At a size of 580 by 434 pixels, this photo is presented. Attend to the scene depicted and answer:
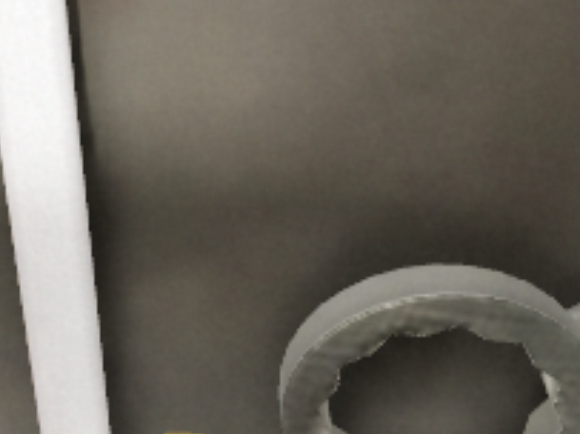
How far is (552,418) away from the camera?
21.5 cm

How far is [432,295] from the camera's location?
192mm

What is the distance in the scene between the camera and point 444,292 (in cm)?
19.2

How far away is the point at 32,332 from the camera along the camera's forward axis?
0.616 feet

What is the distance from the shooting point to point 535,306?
7.70 inches

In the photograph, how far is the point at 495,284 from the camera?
197mm
